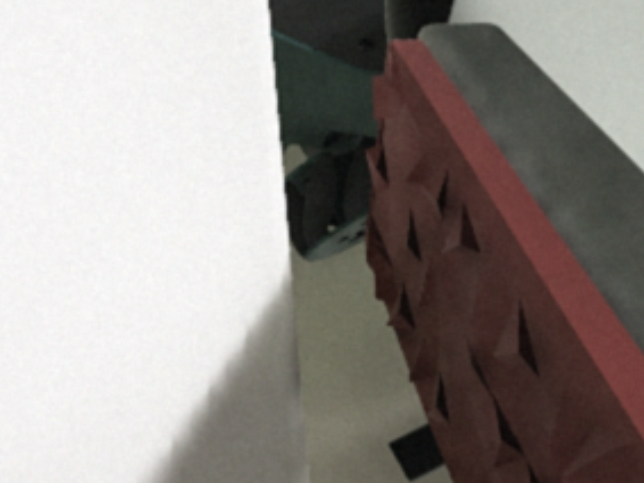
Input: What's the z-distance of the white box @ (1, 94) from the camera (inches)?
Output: 2.4 inches.
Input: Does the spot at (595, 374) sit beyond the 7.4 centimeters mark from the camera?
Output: No.
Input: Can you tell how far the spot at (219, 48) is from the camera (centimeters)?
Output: 6.4 centimeters.
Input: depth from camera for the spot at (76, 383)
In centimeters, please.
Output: 5.8 centimeters.
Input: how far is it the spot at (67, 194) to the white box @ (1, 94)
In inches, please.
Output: 0.3 inches.
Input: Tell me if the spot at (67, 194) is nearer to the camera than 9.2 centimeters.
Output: Yes.
